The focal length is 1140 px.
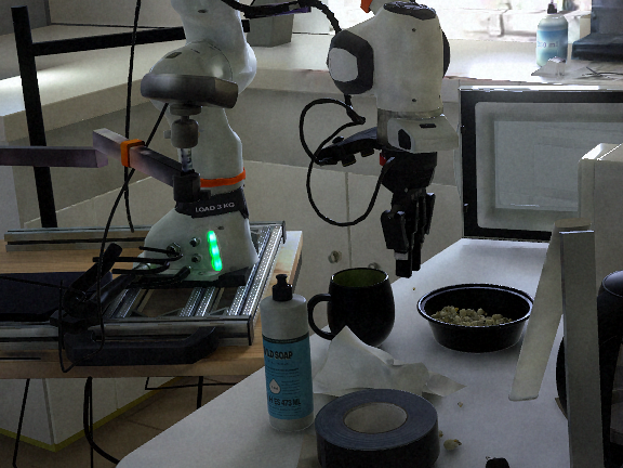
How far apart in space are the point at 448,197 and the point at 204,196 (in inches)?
62.48

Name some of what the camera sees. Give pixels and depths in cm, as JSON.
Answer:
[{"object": "soap bottle", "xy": [286, 402], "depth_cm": 149.6}, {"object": "black cable", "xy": [151, 271], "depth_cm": 176.7}]

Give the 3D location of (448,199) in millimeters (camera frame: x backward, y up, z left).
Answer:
(-2877, 86, -344)

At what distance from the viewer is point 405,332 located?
1.809 metres

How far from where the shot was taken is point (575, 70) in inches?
108.21

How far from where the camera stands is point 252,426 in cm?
153.4

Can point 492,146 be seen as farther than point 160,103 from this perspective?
Yes

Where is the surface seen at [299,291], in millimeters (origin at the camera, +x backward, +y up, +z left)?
(-3249, -165, 35)

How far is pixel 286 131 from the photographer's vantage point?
10.247 ft

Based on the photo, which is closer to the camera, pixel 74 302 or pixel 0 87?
pixel 74 302

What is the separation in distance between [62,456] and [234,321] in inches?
56.41

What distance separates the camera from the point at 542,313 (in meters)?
1.165

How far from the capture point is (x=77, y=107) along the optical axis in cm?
283.1

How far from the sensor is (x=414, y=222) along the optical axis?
59.55 inches

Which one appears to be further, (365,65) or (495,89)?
(495,89)

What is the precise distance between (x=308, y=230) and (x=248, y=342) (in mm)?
1395

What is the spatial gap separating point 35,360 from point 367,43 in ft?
2.420

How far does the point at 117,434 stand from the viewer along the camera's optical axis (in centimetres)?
313.2
